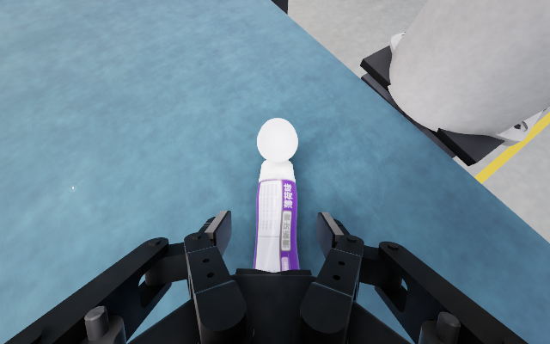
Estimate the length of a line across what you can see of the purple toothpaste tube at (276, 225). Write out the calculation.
Real span ≈ 3.2 cm
Edge pixels: (256, 225), (296, 225)
Apparent span = 296 − 256 = 40 px
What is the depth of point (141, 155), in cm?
20.7
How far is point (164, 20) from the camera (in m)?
0.285
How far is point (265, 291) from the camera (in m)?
0.069
